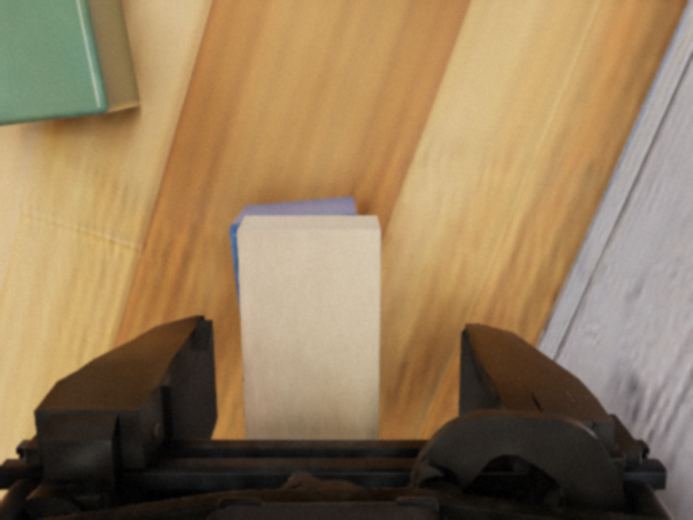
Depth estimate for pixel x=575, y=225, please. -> Maybe 196 mm.
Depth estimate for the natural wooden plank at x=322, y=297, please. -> Maybe 153 mm.
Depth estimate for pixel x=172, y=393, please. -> Maybe 120 mm.
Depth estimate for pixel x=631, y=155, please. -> Maybe 186 mm.
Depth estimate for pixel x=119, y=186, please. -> Maybe 192 mm.
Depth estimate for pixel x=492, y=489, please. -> Maybe 112 mm.
